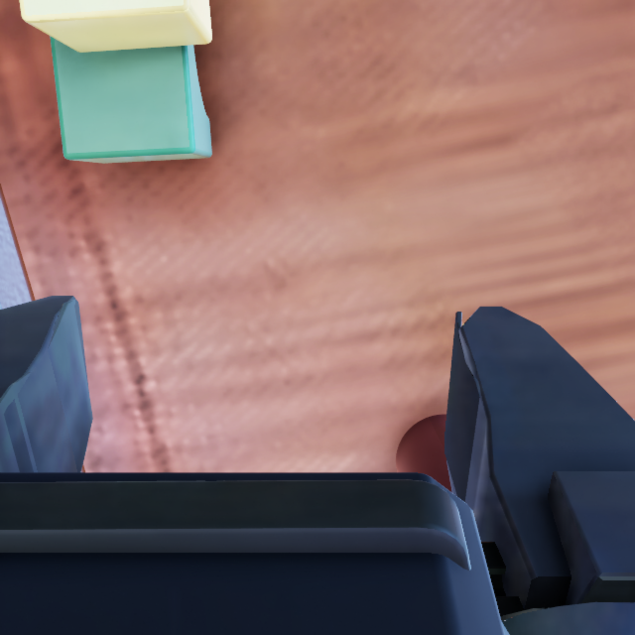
### What's the camera depth reading for pixel (34, 187)?
About 189 mm.

### Which one's nearer, pixel (371, 82) or the green block at pixel (115, 99)?
The green block at pixel (115, 99).

### Give an estimate of the distance between the green block at pixel (115, 99) and pixel (180, 285).
About 55 mm.

### Quick check: how far is pixel (184, 171) from pixel (34, 187)?
About 40 mm.

### What is the distance between the camera and pixel (353, 308)?
About 195 mm.

